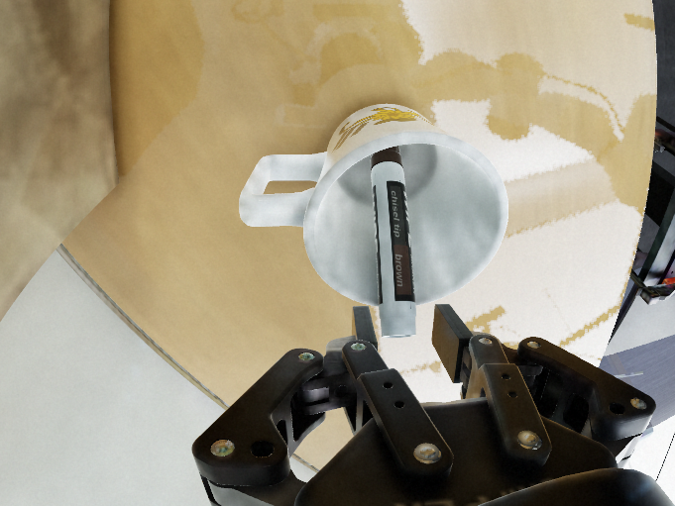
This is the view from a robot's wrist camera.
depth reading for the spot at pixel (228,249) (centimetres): 27.2
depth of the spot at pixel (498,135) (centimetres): 21.9
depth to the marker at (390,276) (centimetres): 17.0
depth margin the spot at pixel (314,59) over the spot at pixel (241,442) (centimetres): 11.3
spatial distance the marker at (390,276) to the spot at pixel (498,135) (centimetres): 13.4
